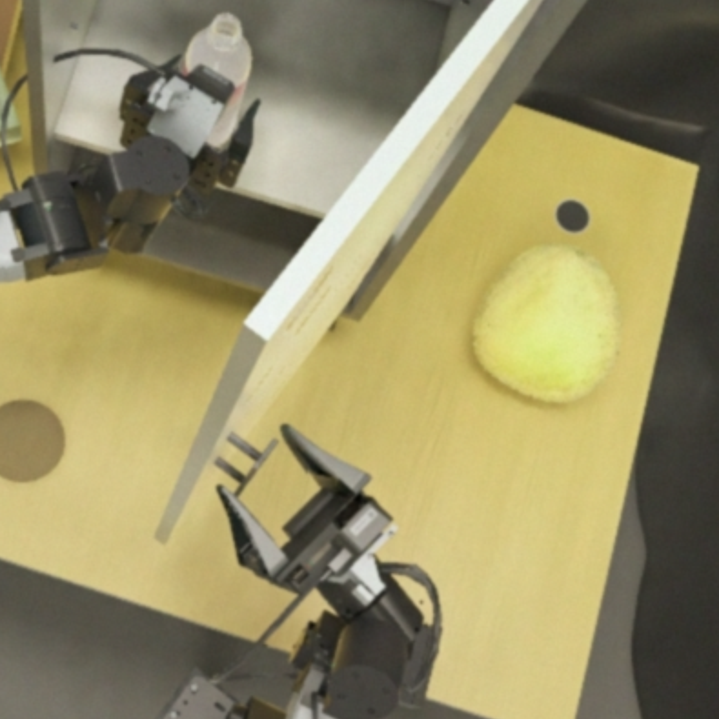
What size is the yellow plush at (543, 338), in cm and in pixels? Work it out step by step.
Physical size ≈ 19.2 cm
Edges: (512, 389), (594, 258)
Apparent size = √((594 − 512)² + (389 − 258)²) = 155 px
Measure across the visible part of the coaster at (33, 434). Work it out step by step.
Physical size ≈ 10.1 cm
Edges: (22, 400), (22, 482)
Apparent size = 482 − 400 = 82 px
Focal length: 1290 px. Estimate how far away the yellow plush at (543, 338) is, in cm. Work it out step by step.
Distance = focal length × physical size / apparent size = 1290 × 19.2 / 155 = 159.8 cm
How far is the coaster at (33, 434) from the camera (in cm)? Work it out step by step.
Distance = focal length × physical size / apparent size = 1290 × 10.1 / 82 = 158.9 cm
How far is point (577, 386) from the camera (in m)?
1.558
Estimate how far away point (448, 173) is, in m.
1.123
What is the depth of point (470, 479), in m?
1.615
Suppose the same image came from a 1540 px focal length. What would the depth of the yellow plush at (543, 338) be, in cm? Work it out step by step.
Distance = focal length × physical size / apparent size = 1540 × 19.2 / 155 = 190.8 cm
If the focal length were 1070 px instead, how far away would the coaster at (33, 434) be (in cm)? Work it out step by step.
Distance = focal length × physical size / apparent size = 1070 × 10.1 / 82 = 131.8 cm
